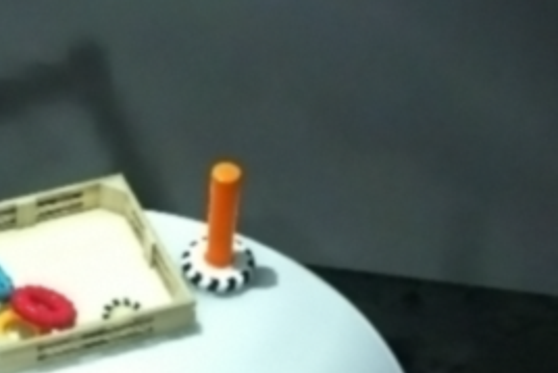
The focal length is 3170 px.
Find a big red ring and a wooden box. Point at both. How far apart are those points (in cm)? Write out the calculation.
Big red ring: at (59, 305), depth ≈ 443.9 cm
Wooden box: at (71, 249), depth ≈ 455.8 cm
Gap across the image ≈ 8.2 cm
Depth gap = 455.8 - 443.9 = 11.9 cm
Distance = √(gap across the image² + depth gap²) = √(8.2² + 11.9²) = 14.5 cm
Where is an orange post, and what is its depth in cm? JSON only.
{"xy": [225, 257], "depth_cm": 452.0}
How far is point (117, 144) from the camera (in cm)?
598.4
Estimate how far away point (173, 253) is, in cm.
457.8
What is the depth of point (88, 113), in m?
5.935
